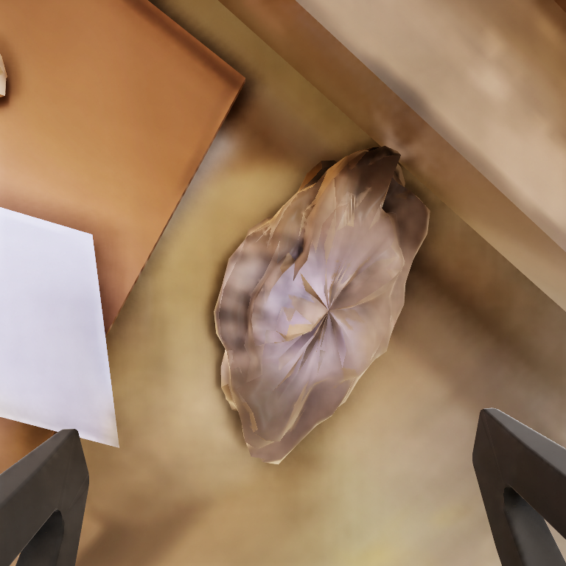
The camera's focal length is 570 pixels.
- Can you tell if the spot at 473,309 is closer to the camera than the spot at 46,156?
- no
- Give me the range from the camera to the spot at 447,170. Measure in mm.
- Maybe 135 mm.
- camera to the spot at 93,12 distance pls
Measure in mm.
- The spot at 93,12 sits about 147 mm away.
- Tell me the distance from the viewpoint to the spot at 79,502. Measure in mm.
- I'd estimate 109 mm.
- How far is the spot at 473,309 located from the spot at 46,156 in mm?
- approx 143 mm
